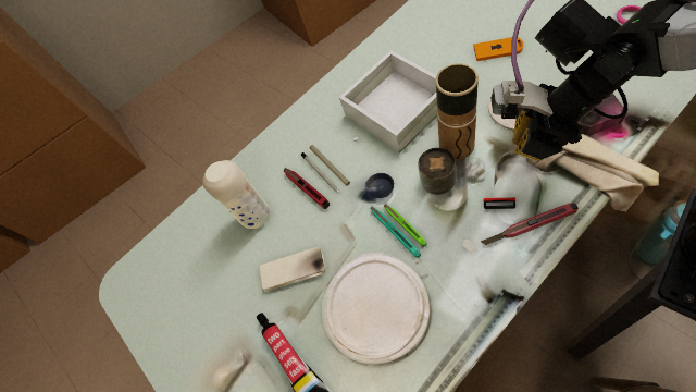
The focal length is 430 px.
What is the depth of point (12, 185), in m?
1.807
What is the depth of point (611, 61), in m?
0.508
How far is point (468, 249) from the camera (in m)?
0.745
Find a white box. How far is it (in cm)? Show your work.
Pixel: (406, 97)
Edges: (365, 129), (426, 69)
Span in pixels = √((426 - 365)² + (129 - 69)²) = 86 px
Real span ≈ 17.4 cm
Distance from the camera = focal length × real span / span in pixels = 430 × 17.4 / 86 = 87.0 cm
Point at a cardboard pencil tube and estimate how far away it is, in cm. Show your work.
Pixel: (460, 102)
Edges: (437, 111), (476, 111)
Span in pixels = 476 - 437 = 39 px
Real span ≈ 6.4 cm
Distance from the camera = focal length × real span / span in pixels = 430 × 6.4 / 39 = 70.6 cm
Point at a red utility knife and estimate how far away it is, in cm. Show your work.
Pixel: (560, 215)
Edges: (482, 243), (577, 206)
Span in pixels = √((577 - 482)² + (243 - 206)²) = 102 px
Real span ≈ 16.8 cm
Distance from the camera = focal length × real span / span in pixels = 430 × 16.8 / 102 = 70.8 cm
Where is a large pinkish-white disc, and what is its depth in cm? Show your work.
Pixel: (382, 320)
Edges: (375, 254), (375, 364)
Span in pixels = 364 - 254 = 110 px
Real span ≈ 18.2 cm
Distance from the camera = focal length × real span / span in pixels = 430 × 18.2 / 110 = 71.1 cm
